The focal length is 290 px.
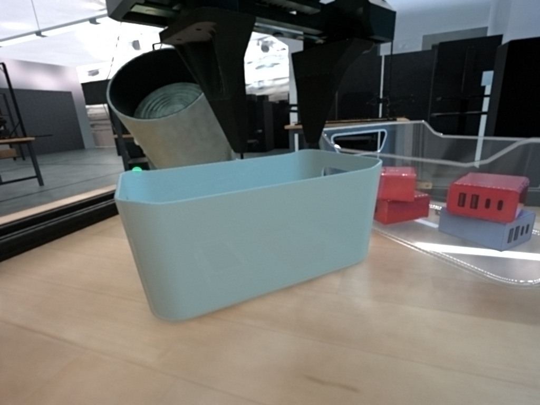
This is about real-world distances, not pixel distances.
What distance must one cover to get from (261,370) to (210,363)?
0.094 ft

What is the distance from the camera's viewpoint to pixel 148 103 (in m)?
0.341

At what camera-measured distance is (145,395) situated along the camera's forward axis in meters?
0.142

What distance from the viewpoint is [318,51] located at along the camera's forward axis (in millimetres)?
211

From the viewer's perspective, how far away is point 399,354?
157mm

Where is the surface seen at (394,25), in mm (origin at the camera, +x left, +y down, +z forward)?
(-91, -130, 211)

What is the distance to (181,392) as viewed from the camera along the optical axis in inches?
5.61

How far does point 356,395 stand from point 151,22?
22.0 centimetres

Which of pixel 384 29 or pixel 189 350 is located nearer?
pixel 189 350

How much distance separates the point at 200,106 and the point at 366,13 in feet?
0.536

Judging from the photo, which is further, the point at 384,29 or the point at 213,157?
the point at 213,157

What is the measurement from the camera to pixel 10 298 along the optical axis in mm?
231

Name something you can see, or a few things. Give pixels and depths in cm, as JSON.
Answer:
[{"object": "bin", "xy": [213, 256], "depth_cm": 18.1}]

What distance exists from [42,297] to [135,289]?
7.3cm

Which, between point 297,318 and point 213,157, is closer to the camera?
point 297,318

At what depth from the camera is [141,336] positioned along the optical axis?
0.182 m

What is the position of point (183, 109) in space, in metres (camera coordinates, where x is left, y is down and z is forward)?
(0.081, -0.087, 0.270)

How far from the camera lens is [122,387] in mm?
147
